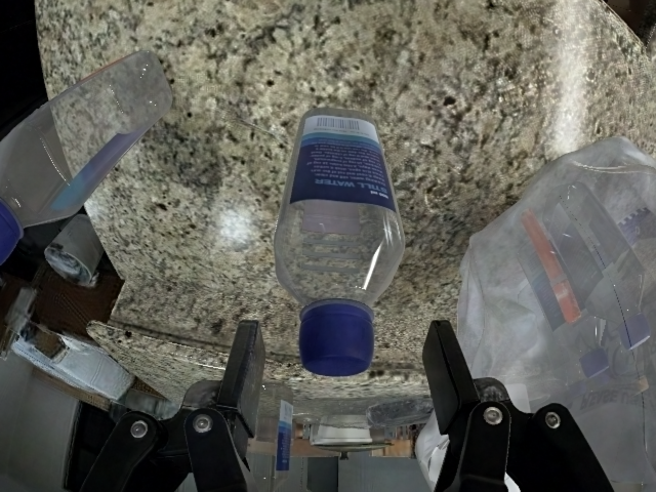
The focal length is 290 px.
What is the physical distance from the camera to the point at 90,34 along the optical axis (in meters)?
0.14

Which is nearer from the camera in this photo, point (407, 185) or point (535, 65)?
point (535, 65)

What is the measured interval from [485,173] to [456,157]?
3.8 centimetres

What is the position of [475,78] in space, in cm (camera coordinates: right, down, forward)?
(11.3, -12.9, 18.1)

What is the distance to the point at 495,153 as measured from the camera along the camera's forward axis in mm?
229

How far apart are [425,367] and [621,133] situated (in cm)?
33.4

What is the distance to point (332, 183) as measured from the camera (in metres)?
0.14

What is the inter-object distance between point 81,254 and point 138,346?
1.55 metres

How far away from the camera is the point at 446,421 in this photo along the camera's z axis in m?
0.08

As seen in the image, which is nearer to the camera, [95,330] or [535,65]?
[535,65]

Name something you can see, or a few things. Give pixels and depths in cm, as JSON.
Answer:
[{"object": "empty water bottle", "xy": [326, 239], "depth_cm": 11.9}, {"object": "grey-white cylinder", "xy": [82, 252], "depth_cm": 130.7}]

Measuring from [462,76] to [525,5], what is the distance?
8.2 cm

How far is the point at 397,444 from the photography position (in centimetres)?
81.3

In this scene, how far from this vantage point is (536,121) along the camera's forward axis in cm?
19.9

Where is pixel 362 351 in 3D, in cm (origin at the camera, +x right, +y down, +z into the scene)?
(1.3, 3.9, 10.3)

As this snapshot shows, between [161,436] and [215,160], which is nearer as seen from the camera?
[161,436]

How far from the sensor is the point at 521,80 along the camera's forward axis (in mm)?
174

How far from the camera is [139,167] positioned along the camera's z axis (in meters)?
0.25
